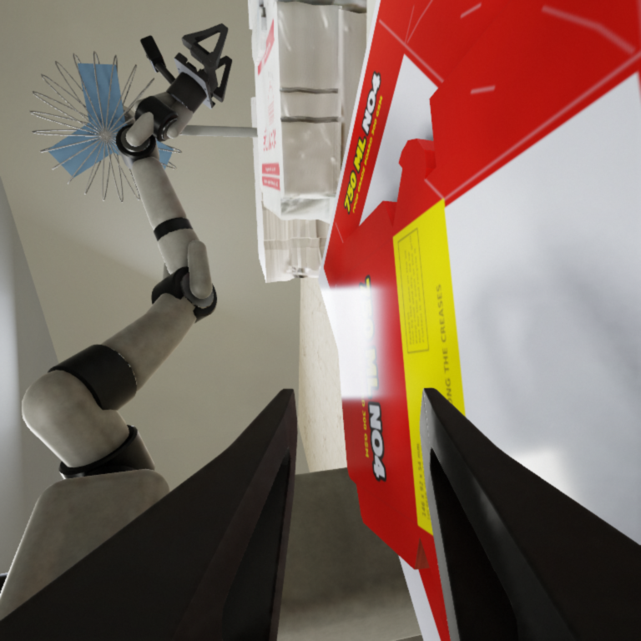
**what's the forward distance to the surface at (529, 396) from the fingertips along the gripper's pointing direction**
Roughly 29 millimeters

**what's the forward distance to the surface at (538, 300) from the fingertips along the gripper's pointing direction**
Roughly 41 millimeters

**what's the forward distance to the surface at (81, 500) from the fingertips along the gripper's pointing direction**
Roughly 185 millimeters

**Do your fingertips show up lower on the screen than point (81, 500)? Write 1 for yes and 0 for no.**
0

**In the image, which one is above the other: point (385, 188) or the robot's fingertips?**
Point (385, 188)

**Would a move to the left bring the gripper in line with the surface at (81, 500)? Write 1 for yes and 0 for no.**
1

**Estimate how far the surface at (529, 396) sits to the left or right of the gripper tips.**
Right 59 millimeters

